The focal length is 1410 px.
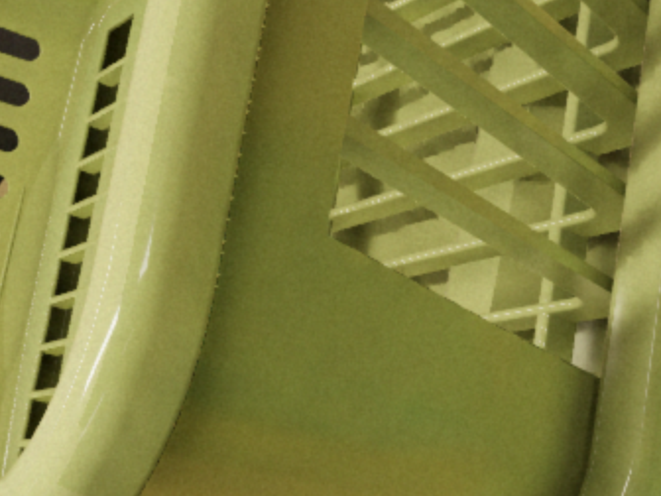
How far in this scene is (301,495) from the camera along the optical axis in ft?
0.75

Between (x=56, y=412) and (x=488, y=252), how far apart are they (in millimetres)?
195

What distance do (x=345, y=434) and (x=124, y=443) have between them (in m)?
0.06

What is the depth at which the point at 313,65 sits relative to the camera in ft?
0.72

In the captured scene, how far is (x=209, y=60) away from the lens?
0.18 metres

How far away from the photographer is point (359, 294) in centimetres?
22.6

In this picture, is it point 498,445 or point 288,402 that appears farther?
point 498,445

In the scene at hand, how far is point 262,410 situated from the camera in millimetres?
210

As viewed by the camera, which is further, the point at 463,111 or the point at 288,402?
the point at 463,111

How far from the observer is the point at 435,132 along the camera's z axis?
39.7 centimetres

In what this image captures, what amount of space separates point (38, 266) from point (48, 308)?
3.0cm

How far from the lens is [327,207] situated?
220 mm

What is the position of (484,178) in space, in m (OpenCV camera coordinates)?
(0.040, -0.018, 0.365)

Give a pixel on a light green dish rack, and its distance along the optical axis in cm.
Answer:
(402, 199), 39.2 cm

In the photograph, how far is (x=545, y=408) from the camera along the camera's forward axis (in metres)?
0.28

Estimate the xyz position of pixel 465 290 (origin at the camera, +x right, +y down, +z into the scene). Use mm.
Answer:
(35, 11, 364)

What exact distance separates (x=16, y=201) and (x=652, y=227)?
0.40 meters

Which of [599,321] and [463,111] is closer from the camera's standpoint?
[463,111]
